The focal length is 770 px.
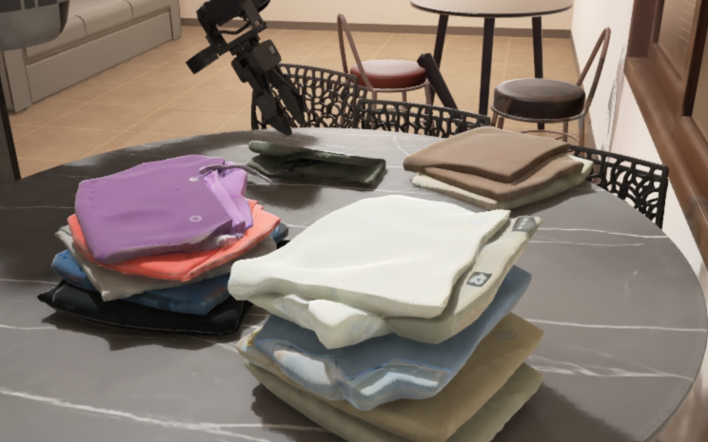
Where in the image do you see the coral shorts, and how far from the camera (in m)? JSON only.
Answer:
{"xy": [264, 220], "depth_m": 1.109}

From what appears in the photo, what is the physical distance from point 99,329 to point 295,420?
1.085ft

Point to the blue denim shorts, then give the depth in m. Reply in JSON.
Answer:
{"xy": [202, 303], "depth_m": 0.983}

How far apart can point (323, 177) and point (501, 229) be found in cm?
66.7

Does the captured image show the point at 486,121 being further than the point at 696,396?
Yes

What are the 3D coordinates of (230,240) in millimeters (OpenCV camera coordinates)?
(-168, 27, 1048)

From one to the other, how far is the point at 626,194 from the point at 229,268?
3.085 ft

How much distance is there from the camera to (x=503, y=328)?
868 mm

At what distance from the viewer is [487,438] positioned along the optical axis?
0.766 meters

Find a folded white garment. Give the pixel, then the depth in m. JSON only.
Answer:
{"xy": [355, 251], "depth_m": 0.874}

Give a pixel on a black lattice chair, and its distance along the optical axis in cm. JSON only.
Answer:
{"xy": [314, 87], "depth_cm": 223.4}

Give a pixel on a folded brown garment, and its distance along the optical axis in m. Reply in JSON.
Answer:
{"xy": [451, 163], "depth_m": 1.430}

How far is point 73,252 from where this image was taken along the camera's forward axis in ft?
3.509

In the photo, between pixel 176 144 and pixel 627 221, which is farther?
pixel 176 144

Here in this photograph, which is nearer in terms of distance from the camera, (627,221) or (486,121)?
(627,221)

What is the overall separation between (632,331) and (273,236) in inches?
20.61

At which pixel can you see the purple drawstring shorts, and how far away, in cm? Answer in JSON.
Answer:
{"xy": [111, 226], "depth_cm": 105.0}

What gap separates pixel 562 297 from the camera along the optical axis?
3.542 ft

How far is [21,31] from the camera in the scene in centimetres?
138.2

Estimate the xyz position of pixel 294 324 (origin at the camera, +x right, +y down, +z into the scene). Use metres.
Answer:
(-0.067, 0.116, 0.861)

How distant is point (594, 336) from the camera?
3.250 feet

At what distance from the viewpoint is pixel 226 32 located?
4.640 feet

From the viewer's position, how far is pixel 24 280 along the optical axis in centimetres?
113.7
